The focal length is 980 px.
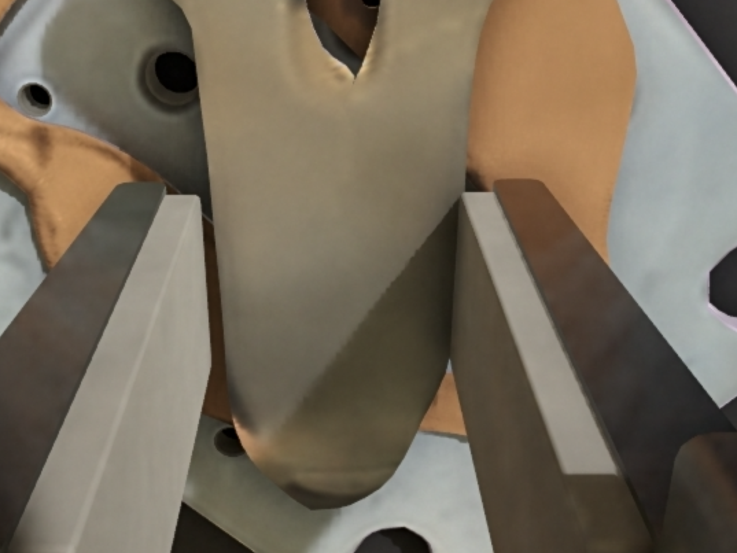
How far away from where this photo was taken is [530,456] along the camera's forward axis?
5.6 cm

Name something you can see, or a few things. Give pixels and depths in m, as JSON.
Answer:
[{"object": "thin metal plate", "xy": [332, 424], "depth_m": 0.097}]

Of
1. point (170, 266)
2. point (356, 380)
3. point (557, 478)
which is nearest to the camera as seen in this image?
point (557, 478)

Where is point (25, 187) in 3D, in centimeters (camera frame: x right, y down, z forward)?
(-3.4, -0.9, 9.7)

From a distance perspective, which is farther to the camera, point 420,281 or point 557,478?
point 420,281

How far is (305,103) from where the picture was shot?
3.18 inches

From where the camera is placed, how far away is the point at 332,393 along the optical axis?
95 mm

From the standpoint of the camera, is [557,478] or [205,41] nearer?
[557,478]

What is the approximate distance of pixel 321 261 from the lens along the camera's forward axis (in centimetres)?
8.8

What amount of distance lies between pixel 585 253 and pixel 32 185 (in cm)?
5.6

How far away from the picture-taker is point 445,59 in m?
0.08

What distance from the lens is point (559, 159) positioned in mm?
97

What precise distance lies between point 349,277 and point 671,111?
0.04m

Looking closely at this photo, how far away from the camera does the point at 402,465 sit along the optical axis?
0.376ft

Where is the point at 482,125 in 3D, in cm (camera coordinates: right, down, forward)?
(1.1, -1.5, 9.6)

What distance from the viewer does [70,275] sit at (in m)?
0.07
